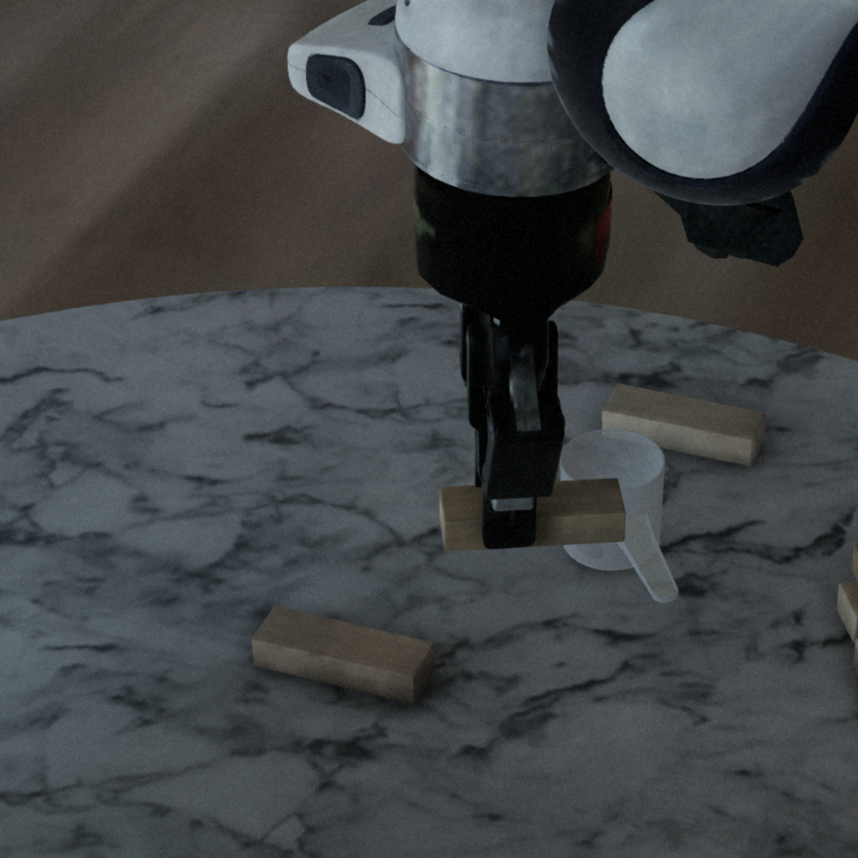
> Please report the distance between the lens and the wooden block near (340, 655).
The depth is 1123mm.
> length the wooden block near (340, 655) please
I'd guess 78mm.
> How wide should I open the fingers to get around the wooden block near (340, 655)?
Close to 29mm.
